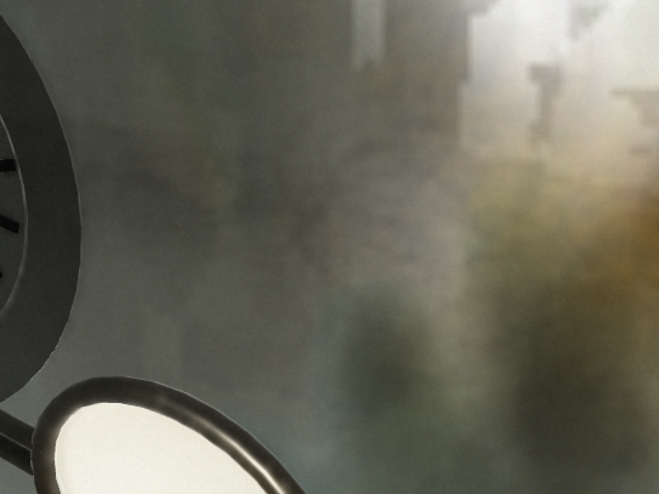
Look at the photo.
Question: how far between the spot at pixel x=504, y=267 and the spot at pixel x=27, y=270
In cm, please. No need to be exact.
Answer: Straight line: 10 centimetres.

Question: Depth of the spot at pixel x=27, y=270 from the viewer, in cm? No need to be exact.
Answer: The depth is 17 centimetres.

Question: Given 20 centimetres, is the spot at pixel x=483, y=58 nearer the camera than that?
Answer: Yes

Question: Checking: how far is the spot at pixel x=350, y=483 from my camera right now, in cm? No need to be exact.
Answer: Maybe 16 centimetres.

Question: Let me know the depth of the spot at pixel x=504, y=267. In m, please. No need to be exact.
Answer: It's roughly 0.14 metres from the lens.

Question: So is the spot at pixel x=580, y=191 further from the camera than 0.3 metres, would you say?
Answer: No

